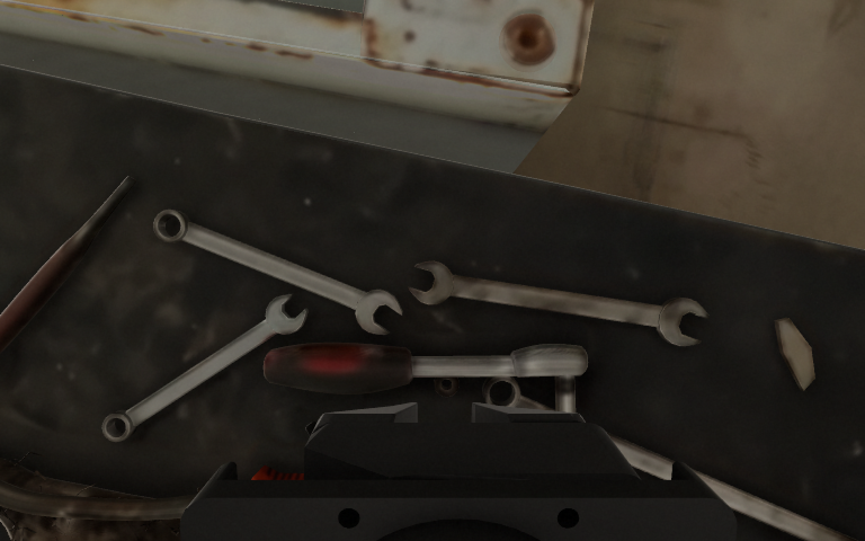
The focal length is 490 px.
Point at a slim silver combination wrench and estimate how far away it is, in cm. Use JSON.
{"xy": [228, 245], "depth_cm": 22.5}
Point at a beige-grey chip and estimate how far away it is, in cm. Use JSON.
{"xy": [797, 362], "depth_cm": 22.4}
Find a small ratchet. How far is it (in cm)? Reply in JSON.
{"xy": [297, 365], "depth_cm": 20.6}
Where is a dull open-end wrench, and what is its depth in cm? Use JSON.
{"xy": [670, 311], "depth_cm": 22.3}
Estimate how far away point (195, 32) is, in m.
0.23
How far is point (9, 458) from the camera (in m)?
0.23
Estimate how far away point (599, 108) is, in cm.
102.7
